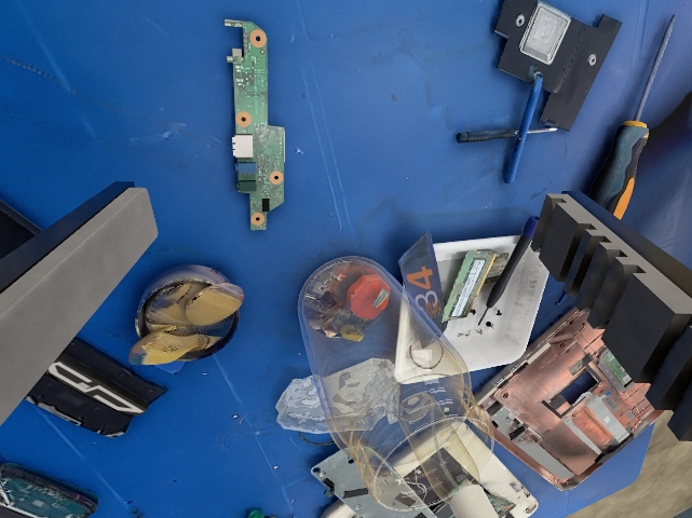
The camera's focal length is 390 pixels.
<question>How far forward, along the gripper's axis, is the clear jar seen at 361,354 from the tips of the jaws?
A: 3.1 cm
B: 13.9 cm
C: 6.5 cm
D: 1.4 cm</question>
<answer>C</answer>
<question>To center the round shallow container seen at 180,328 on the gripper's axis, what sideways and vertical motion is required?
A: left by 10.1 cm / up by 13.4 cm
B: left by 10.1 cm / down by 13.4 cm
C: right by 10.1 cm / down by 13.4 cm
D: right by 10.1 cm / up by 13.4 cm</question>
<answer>B</answer>
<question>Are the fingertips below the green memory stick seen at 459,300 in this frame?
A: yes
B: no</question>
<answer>B</answer>
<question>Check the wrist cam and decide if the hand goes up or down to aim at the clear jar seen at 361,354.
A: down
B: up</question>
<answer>A</answer>
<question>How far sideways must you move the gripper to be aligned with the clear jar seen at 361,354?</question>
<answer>right by 0.8 cm</answer>
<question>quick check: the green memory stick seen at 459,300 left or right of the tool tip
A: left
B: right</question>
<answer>B</answer>
